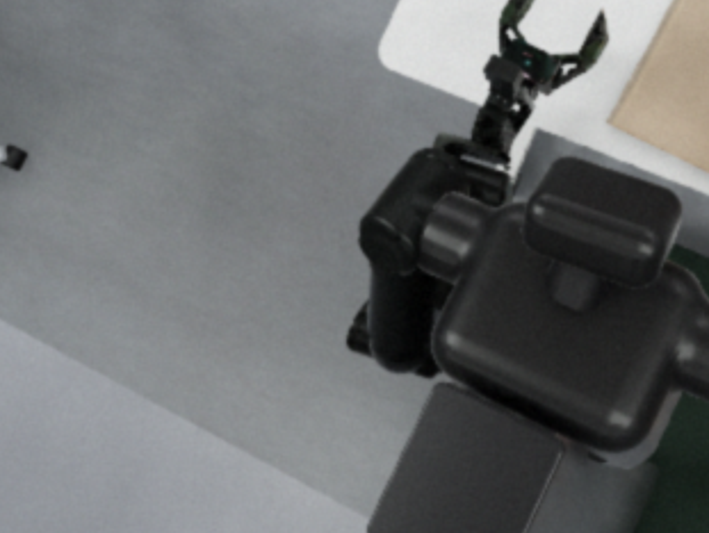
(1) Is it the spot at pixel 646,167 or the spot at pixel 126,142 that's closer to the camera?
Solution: spot at pixel 646,167
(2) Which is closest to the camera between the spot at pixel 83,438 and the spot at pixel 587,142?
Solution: spot at pixel 587,142
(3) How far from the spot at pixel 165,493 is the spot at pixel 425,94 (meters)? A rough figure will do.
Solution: 1.0
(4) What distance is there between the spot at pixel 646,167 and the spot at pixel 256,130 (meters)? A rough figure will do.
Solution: 1.3
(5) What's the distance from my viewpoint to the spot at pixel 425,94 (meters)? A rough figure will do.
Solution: 3.1
